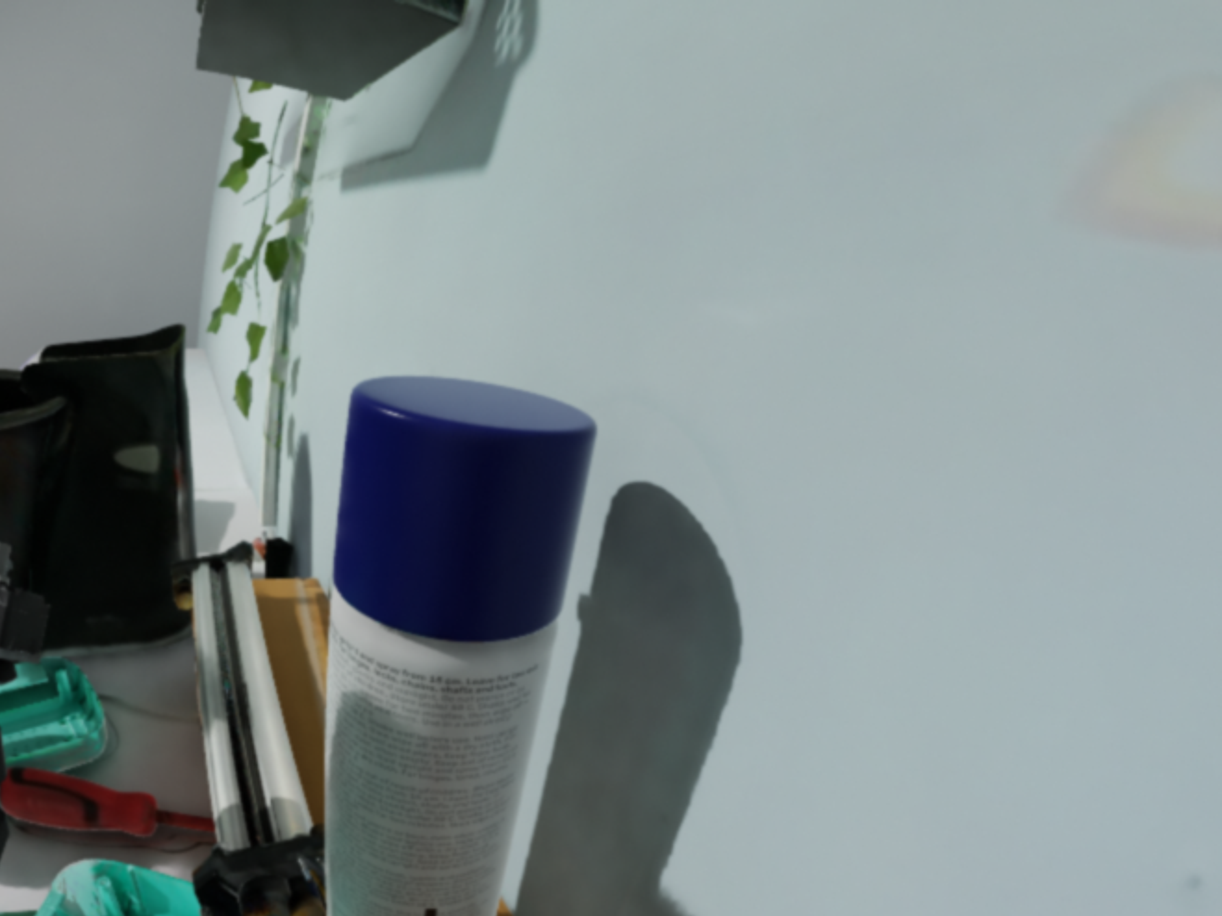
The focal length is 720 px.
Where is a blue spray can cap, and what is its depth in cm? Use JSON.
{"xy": [479, 455], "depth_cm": 13.4}
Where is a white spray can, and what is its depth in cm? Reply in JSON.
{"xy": [418, 724], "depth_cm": 15.5}
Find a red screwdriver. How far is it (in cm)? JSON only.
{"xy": [28, 790], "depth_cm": 29.4}
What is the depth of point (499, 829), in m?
0.18
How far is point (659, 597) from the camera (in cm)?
18.5
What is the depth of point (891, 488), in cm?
12.5
